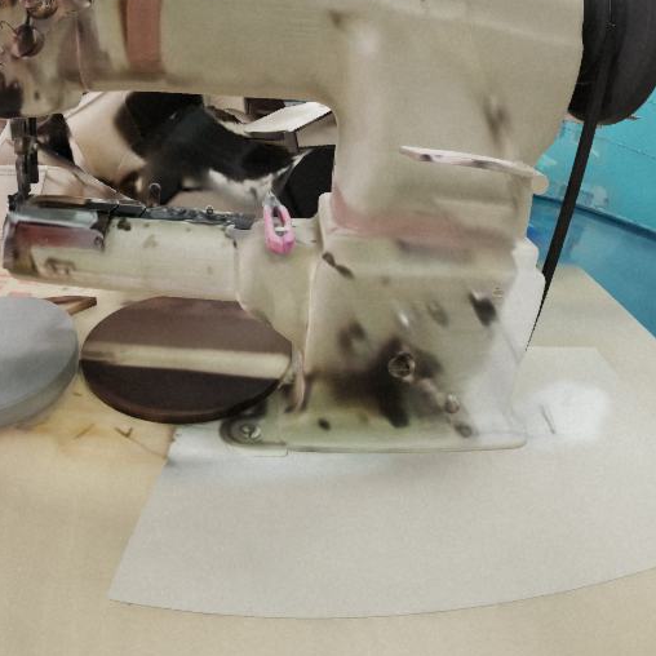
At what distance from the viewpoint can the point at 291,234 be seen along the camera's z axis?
34.1cm

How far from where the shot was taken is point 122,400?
38.1cm

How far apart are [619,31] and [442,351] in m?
0.270

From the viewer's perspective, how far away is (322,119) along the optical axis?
548 millimetres

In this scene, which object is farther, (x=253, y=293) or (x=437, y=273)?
(x=253, y=293)

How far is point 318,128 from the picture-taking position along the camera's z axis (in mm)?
554

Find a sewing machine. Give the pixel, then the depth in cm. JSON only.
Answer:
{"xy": [453, 54], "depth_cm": 27.2}

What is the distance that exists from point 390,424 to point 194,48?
1.014 ft

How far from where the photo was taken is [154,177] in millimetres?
655

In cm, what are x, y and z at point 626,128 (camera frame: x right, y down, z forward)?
(62.3, -40.0, 85.2)

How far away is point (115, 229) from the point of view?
1.159ft

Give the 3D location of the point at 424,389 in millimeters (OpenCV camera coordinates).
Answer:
(74, 48, 381)

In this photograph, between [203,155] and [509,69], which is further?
[203,155]

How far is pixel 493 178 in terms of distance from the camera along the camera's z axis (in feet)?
1.049

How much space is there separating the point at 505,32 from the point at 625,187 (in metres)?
0.816

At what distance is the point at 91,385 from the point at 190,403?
0.300 ft

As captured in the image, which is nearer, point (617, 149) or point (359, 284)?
point (359, 284)

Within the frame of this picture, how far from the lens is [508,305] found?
1.162ft
